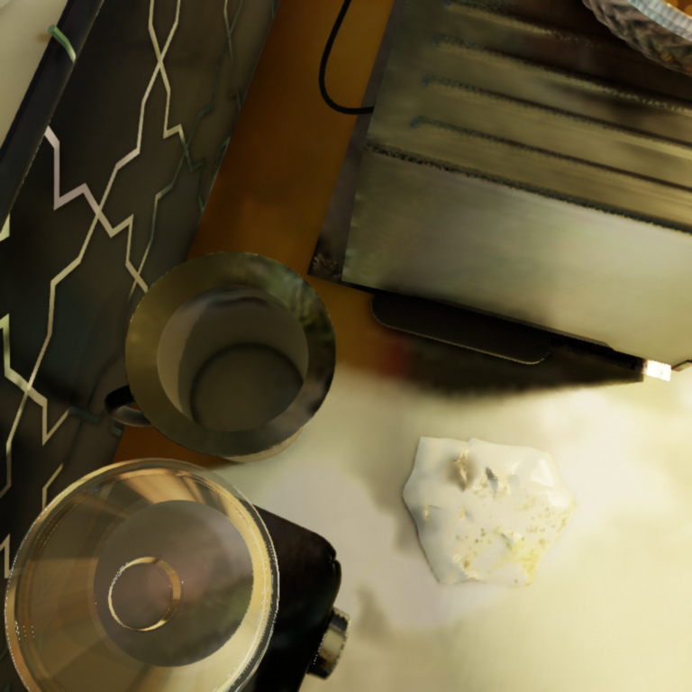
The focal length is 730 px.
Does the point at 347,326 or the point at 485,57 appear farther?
the point at 347,326

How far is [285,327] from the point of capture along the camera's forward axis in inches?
21.25

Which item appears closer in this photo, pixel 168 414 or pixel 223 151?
pixel 168 414

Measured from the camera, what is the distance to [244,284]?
478 millimetres

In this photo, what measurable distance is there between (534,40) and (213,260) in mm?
237

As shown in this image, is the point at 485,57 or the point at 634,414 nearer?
the point at 485,57

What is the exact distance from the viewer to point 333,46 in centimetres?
71.9

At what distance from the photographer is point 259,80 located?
0.70 meters

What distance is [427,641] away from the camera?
58.9cm

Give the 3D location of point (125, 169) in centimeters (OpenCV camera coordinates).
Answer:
(-13.7, -11.0, 45.4)

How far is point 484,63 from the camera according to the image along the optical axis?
1.407 ft

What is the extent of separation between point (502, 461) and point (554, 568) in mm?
97

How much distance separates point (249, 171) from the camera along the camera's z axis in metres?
0.68

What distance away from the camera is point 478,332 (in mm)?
647

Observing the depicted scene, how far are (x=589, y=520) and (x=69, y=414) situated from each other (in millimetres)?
427

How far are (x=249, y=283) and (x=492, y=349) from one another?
0.26 meters

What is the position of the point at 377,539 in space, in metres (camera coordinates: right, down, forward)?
(0.026, 0.161, 0.606)
